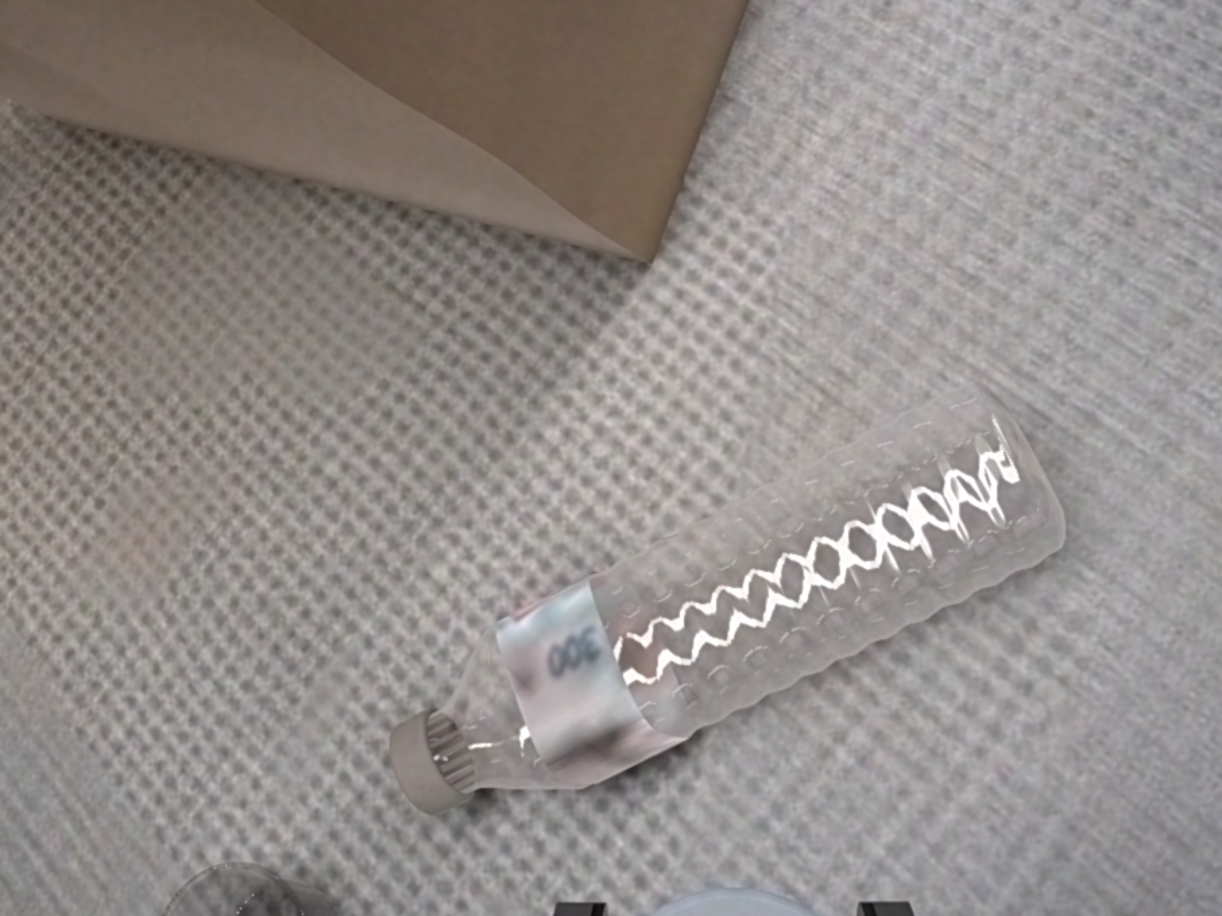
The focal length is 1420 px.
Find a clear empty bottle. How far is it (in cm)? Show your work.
Location: (781, 617)
Endpoints: (433, 756), (1034, 455)
Span in the image = √((1034 − 433)² + (756 − 455)²) = 672 px
Real span ≈ 19.3 cm
Depth = focal length × real span ÷ span in the image = 1420 × 19.3 ÷ 672 = 40.8 cm
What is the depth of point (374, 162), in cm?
45.1
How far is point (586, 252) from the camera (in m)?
0.496
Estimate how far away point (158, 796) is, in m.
0.488
